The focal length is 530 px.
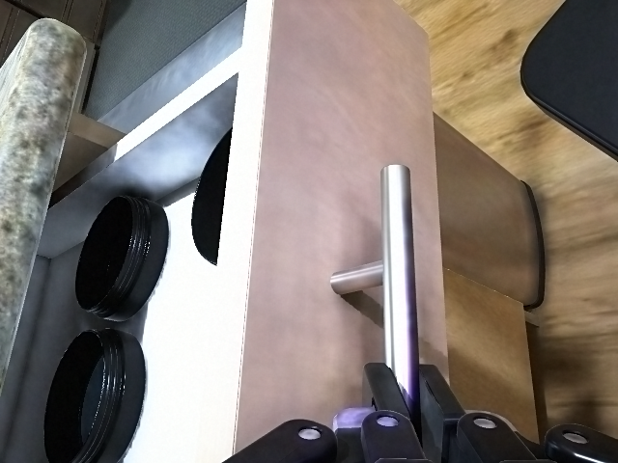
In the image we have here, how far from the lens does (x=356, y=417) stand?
0.133m

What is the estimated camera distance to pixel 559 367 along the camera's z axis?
0.856m

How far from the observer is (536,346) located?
2.929ft

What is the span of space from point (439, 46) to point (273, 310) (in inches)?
48.78

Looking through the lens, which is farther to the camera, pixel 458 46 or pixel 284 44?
pixel 458 46

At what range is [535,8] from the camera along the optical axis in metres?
1.100

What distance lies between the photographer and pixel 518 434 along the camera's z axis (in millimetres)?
128

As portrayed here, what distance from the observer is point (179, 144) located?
1.128 ft

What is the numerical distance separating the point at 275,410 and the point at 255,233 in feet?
0.179

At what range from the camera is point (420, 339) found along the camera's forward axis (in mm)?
221

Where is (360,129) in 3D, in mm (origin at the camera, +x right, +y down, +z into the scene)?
(22, -44, 228)

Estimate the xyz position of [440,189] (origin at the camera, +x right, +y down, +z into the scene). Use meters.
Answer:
(0.180, -0.057, 0.718)

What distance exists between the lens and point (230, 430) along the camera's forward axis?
0.479 feet

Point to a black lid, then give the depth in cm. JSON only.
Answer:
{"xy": [109, 379], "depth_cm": 33.2}

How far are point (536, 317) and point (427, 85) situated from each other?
28.58 inches

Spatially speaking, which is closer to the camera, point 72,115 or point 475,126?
point 72,115

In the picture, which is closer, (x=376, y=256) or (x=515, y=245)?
(x=376, y=256)

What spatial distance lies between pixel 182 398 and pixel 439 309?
0.168m
